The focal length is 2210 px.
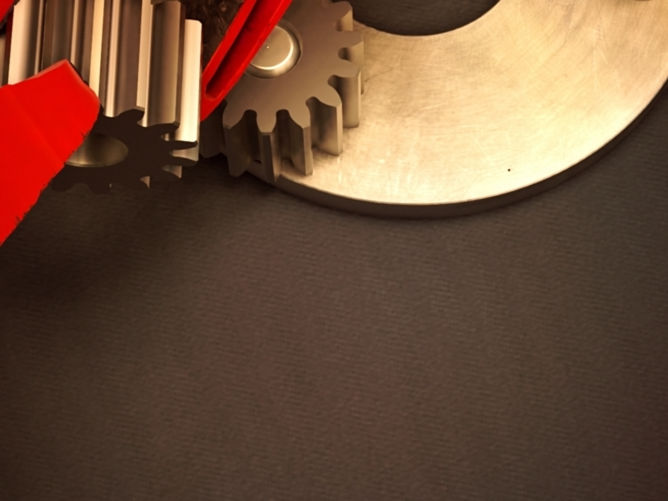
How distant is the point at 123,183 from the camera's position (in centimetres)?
42.8

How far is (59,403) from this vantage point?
490mm

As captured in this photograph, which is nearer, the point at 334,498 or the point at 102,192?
the point at 102,192

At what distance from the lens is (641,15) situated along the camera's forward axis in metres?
0.517

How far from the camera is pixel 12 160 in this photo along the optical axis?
35.1 cm

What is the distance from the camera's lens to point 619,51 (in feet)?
1.683

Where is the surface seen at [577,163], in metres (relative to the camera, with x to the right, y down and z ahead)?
(0.055, -0.020, 0.503)

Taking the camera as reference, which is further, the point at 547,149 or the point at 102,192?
the point at 547,149

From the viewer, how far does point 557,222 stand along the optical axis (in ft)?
1.657

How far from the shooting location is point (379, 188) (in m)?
0.500

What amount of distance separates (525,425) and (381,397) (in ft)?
0.106

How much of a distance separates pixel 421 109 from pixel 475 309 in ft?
0.158

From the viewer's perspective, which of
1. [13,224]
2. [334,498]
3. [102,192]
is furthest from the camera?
[334,498]

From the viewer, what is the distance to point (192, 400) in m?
0.490

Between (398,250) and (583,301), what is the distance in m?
0.043

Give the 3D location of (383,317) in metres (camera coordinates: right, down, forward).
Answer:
(0.011, 0.015, 0.497)

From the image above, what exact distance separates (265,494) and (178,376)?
3.4cm

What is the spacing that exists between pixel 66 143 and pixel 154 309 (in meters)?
0.139

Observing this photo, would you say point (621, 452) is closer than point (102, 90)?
No

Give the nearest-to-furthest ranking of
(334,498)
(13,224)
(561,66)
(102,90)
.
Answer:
(13,224), (102,90), (334,498), (561,66)

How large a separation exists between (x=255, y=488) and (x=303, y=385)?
0.026 m

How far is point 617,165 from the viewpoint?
0.510 meters

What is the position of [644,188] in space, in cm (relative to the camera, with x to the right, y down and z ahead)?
(7.1, -1.4, 50.8)
